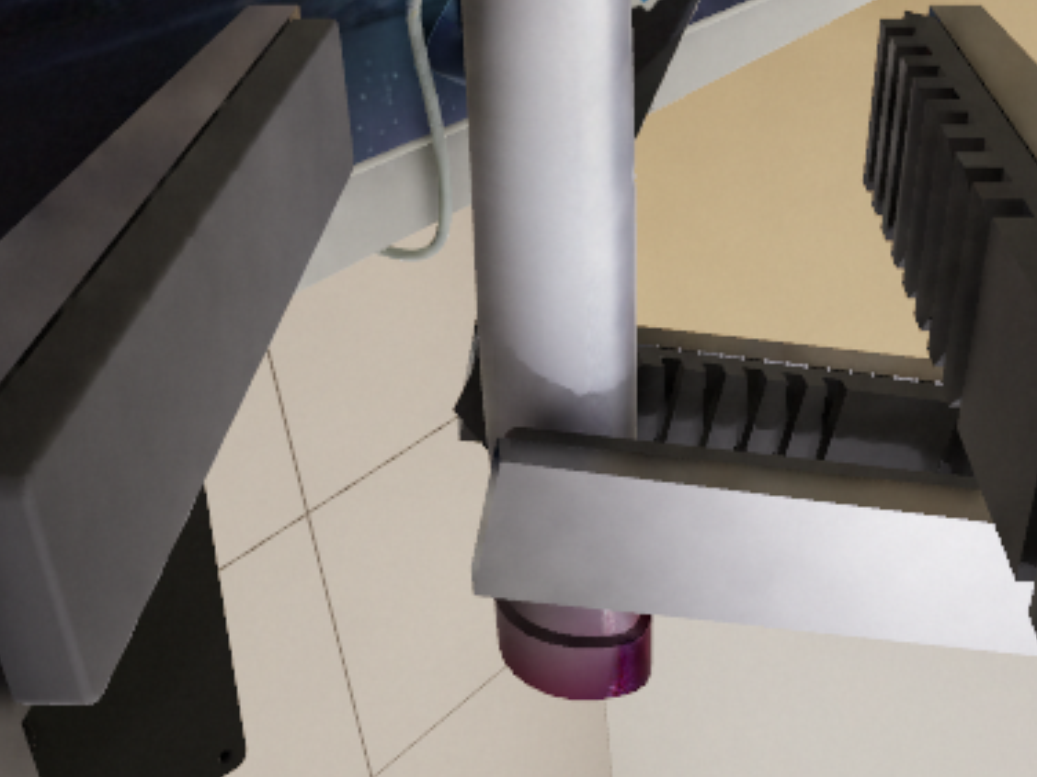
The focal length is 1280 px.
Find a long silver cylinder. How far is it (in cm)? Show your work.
Pixel: (525, 238)
Edge pixels: (469, 146), (633, 141)
Size in pixels = sqrt((633 - 469)**2 + (146 - 141)**2) = 164 px
Real size ~ 1.2 cm
Depth = focal length * real size / size in pixels = 1280 * 1.2 / 164 = 9.4 cm
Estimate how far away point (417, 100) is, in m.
0.392
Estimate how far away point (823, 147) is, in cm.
123.8
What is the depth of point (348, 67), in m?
0.368
